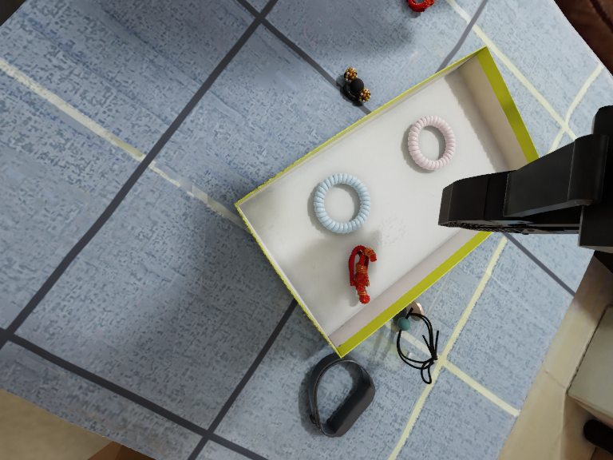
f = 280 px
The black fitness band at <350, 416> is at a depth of 25.3 cm.
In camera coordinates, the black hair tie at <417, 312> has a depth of 27.0 cm.
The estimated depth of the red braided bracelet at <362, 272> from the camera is 25.7 cm.
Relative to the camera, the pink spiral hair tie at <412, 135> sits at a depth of 27.8 cm.
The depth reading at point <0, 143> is 20.1 cm.
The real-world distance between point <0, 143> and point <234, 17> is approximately 20.3 cm.
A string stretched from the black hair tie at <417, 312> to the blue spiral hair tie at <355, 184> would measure 13.7 cm.
